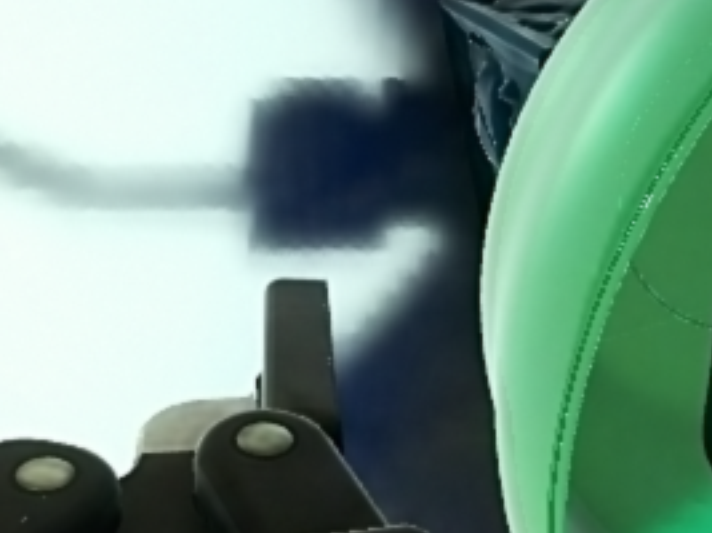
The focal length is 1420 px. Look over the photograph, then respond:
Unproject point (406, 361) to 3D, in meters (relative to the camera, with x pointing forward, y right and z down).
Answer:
(0.305, 0.011, 0.020)

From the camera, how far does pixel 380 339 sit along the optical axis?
0.990 ft

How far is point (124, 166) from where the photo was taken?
0.275 m

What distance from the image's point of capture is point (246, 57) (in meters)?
0.273

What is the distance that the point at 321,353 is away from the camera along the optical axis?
0.144 meters

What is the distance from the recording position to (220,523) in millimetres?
115

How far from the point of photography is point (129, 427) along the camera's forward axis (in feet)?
0.968

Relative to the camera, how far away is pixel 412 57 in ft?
0.922

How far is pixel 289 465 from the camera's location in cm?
11.8

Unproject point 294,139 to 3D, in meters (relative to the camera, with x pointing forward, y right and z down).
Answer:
(0.281, -0.012, -0.025)

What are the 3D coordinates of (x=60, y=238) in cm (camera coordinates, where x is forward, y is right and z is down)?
(27.7, -5.8, -0.6)

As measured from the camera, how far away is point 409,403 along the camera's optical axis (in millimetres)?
309

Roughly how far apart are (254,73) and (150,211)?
0.113 feet
